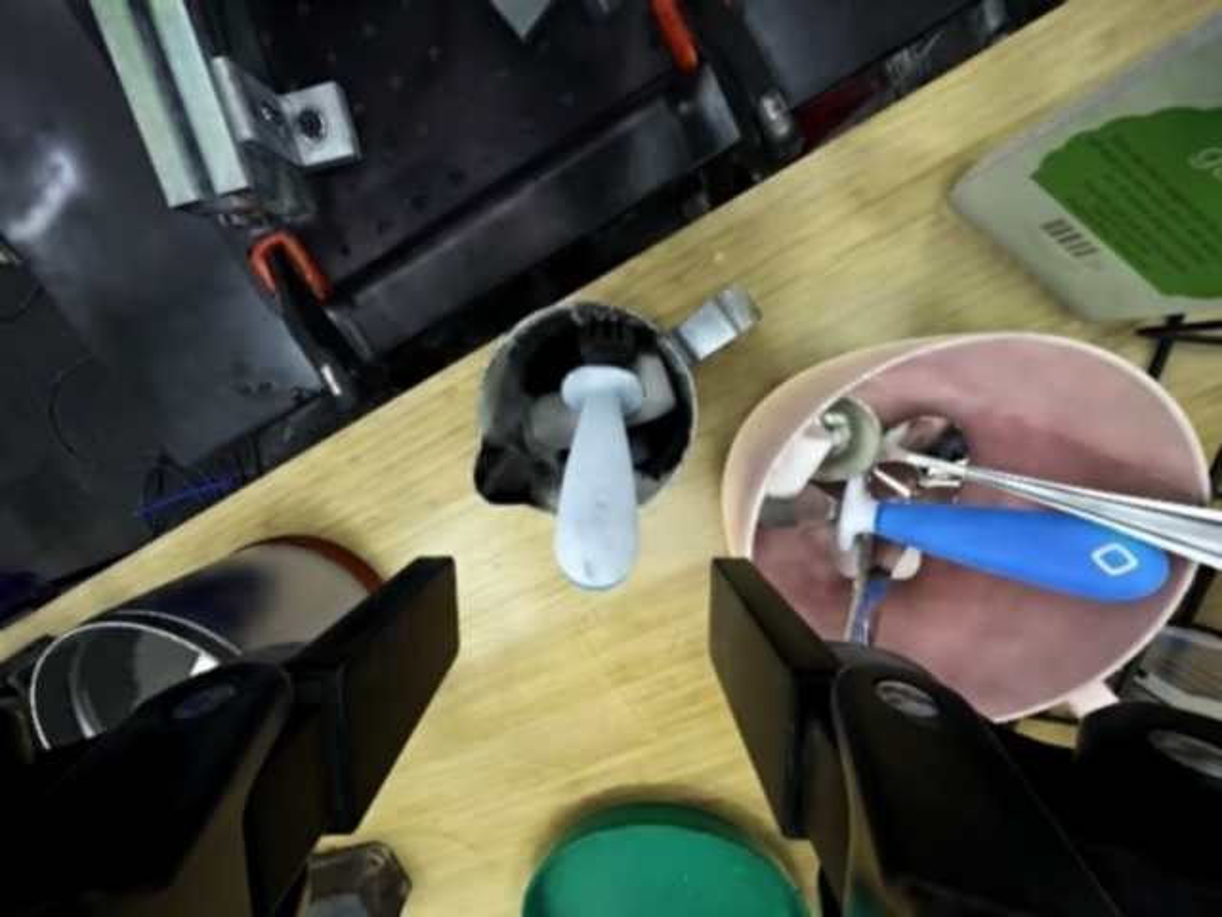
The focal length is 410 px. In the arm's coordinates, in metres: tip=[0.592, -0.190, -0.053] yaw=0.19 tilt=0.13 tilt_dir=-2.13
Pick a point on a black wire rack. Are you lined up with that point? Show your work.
Black wire rack: pixel (1159, 360)
Where the gripper would land: (596, 554)
Error right in the picture ≈ 0.235 m
Error up in the picture ≈ 0.048 m
Picture right, in the arm's axes = (cos(yaw), sin(yaw)) = (cos(0.19), sin(0.19)) = (0.982, 0.189)
Picture up, in the arm's axes = (-sin(yaw), cos(yaw)) = (-0.189, 0.982)
Move = error right · picture right + error up · picture up = 0.235 · (0.982, 0.189) + 0.048 · (-0.189, 0.982) = (0.222, 0.092) m
Target = tip + move = (0.592, -0.190) + (0.222, 0.092) = (0.814, -0.098) m
Length of the move = √(0.222² + 0.092²) = 0.240 m
Lined up (within 0.02 m)? 0.240 ≥ 0.02, so no
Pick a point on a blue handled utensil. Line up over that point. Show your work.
Blue handled utensil: pixel (1119, 560)
Where the gripper would land: (596, 554)
Error right in the picture ≈ 0.149 m
Error up in the picture ≈ -0.008 m
Picture right, in the arm's axes = (cos(yaw), sin(yaw)) = (cos(0.19), sin(0.19)) = (0.982, 0.189)
Picture up, in the arm's axes = (-sin(yaw), cos(yaw)) = (-0.189, 0.982)
Move = error right · picture right + error up · picture up = 0.149 · (0.982, 0.189) + (-0.008) · (-0.189, 0.982) = (0.148, 0.020) m
Target = tip + move = (0.592, -0.190) + (0.148, 0.020) = (0.740, -0.170) m
Length of the move = √(0.148² + 0.020²) = 0.149 m
Already lined up (within 0.02 m)? 0.149 ≥ 0.02, so no
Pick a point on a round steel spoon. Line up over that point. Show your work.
Round steel spoon: pixel (1186, 535)
Where the gripper would land: (596, 554)
Error right in the picture ≈ 0.159 m
Error up in the picture ≈ 0.001 m
Picture right, in the arm's axes = (cos(yaw), sin(yaw)) = (cos(0.19), sin(0.19)) = (0.982, 0.189)
Picture up, in the arm's axes = (-sin(yaw), cos(yaw)) = (-0.189, 0.982)
Move = error right · picture right + error up · picture up = 0.159 · (0.982, 0.189) + 0.001 · (-0.189, 0.982) = (0.156, 0.031) m
Target = tip + move = (0.592, -0.190) + (0.156, 0.031) = (0.748, -0.159) m
Length of the move = √(0.156² + 0.031²) = 0.159 m
Already lined up (within 0.02 m)? 0.159 ≥ 0.02, so no
